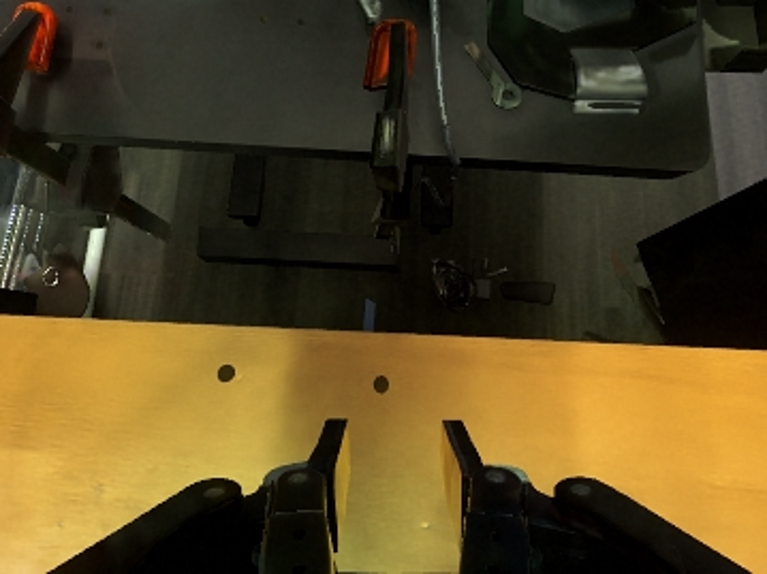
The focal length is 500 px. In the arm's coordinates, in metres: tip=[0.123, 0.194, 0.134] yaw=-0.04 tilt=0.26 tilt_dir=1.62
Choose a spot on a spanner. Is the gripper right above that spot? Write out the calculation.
Spanner: at (490, 77)
Where the gripper would land: (397, 417)
Error right in the picture ≈ 0.059 m
Error up in the picture ≈ 0.201 m
Picture right, in the arm's axes = (cos(yaw), sin(yaw)) = (cos(-0.04), sin(-0.04)) = (0.999, -0.040)
Picture up, in the arm's axes = (-sin(yaw), cos(yaw)) = (0.040, 0.999)
Move = error right × picture right + error up × picture up = 0.059 × (0.999, -0.040) + 0.201 × (0.040, 0.999) = (0.067, 0.198) m
Goal = tip + move = (0.123, 0.194) + (0.067, 0.198) = (0.190, 0.392) m
Distance to move = √(0.067² + 0.198²) = 0.209 m
Lined up (within 0.02 m)? 0.209 ≥ 0.02, so no
